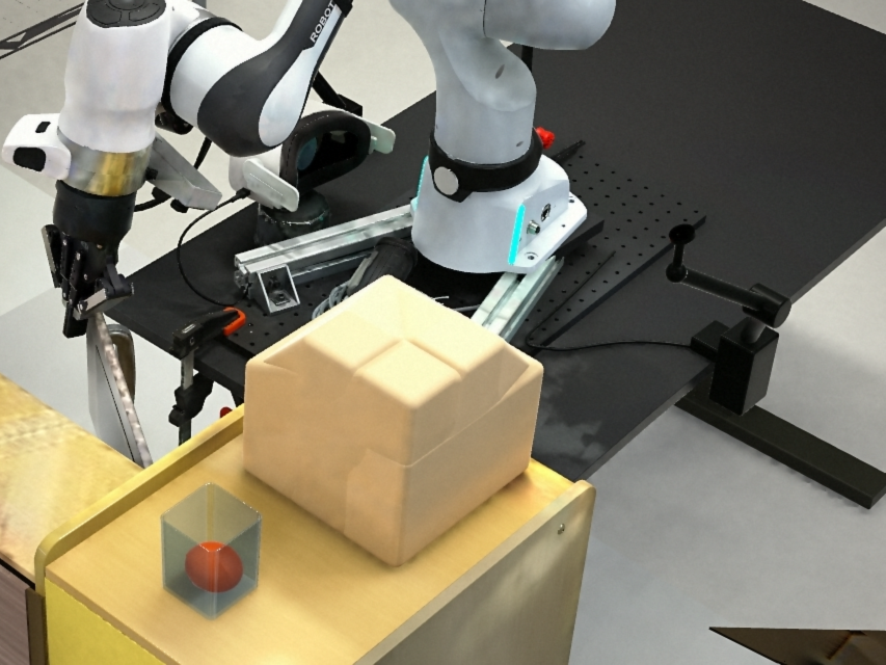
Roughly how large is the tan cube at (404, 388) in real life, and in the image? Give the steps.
True span ≈ 21.0 cm
Edges: (319, 518), (455, 311)
Span in pixels = √((455 − 319)² + (518 − 311)²) = 248 px
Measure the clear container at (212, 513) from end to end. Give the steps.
True span ≈ 10.8 cm
Edges: (210, 482), (210, 620)
Span in pixels = 620 − 482 = 138 px
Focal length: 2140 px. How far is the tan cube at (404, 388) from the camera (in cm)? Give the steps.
Distance from the camera = focal length × true span ÷ span in pixels = 2140 × 21.0 ÷ 248 = 181.2 cm
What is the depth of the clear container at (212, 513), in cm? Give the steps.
Distance from the camera = focal length × true span ÷ span in pixels = 2140 × 10.8 ÷ 138 = 167.5 cm
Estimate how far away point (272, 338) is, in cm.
242.8
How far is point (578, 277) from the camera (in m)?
2.548
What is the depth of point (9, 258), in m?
3.723
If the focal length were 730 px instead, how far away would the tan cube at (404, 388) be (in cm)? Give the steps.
Distance from the camera = focal length × true span ÷ span in pixels = 730 × 21.0 ÷ 248 = 61.8 cm
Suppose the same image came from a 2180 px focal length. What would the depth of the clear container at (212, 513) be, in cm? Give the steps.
Distance from the camera = focal length × true span ÷ span in pixels = 2180 × 10.8 ÷ 138 = 170.6 cm
